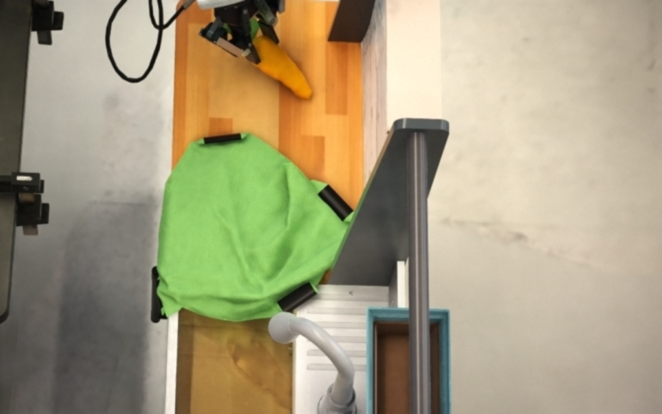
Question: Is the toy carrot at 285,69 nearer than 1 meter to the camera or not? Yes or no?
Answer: no

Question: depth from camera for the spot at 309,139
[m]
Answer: approx. 2.7 meters

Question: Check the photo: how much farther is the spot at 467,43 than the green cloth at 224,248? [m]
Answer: approx. 0.8 meters

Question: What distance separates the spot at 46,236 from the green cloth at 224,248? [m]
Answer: approx. 0.7 meters

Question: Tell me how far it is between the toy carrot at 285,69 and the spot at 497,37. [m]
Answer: approx. 0.8 meters

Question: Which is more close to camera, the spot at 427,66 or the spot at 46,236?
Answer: the spot at 427,66

